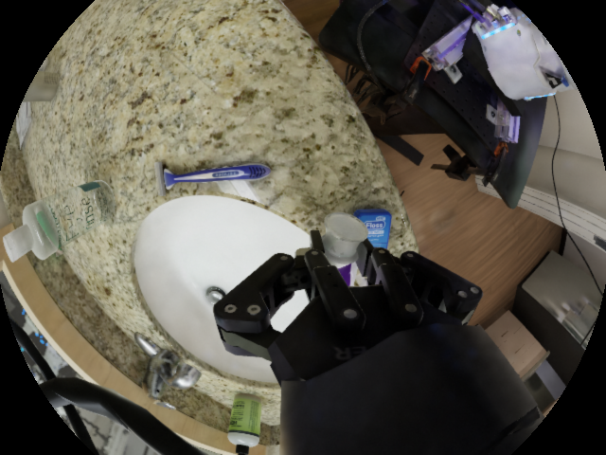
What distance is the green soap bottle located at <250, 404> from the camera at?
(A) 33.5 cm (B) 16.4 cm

(A) 33.5 cm

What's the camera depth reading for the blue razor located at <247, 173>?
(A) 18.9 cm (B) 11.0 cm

(A) 18.9 cm

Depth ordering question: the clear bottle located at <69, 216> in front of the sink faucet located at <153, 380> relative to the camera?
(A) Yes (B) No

(A) Yes

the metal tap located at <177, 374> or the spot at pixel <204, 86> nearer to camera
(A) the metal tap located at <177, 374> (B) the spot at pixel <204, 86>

(B) the spot at pixel <204, 86>

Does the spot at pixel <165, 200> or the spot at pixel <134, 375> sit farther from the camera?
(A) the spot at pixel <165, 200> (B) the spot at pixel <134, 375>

(B) the spot at pixel <134, 375>

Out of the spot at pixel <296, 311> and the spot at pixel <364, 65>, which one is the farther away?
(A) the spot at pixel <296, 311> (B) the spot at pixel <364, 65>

(A) the spot at pixel <296, 311>

